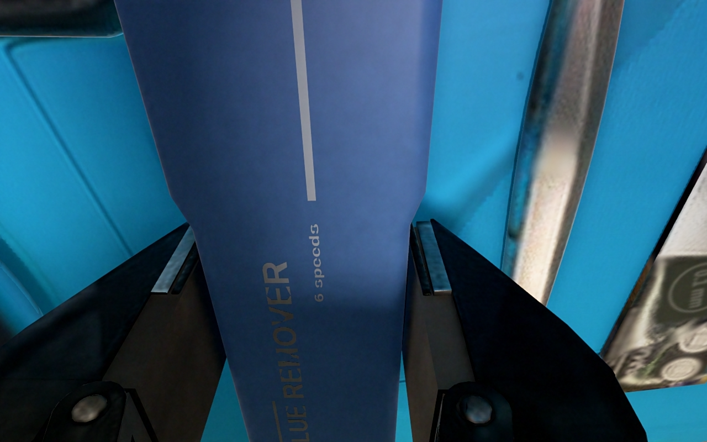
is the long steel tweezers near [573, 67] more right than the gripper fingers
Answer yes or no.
yes
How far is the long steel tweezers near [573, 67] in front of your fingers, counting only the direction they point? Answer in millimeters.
That'd be 15 mm.
